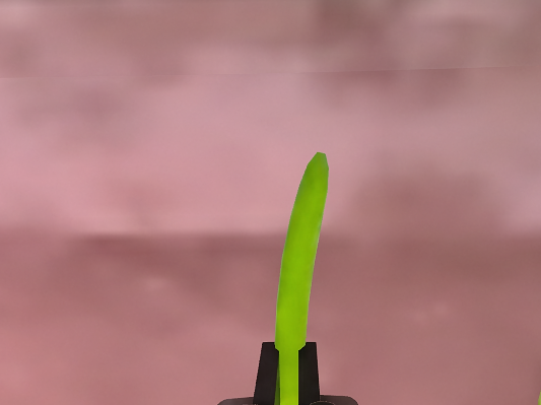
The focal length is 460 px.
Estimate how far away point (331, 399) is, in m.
0.14
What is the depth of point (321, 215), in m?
0.16
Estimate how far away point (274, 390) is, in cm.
14.6
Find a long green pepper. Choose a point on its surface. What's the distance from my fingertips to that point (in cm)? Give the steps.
Where the fingertips would meet: at (290, 365), depth: about 17.6 cm
Long green pepper: at (294, 285), depth: about 16.0 cm
Ahead = object depth - fingertip depth = 16.0 - 17.6 = -1.6 cm
Right of the fingertips: about 0.2 cm
Down from the fingertips: about -3.4 cm
Distance = sqrt(ahead^2 + right^2 + down^2) = sqrt((-1.6)^2 + 0.2^2 + (-3.4)^2) = 3.8 cm
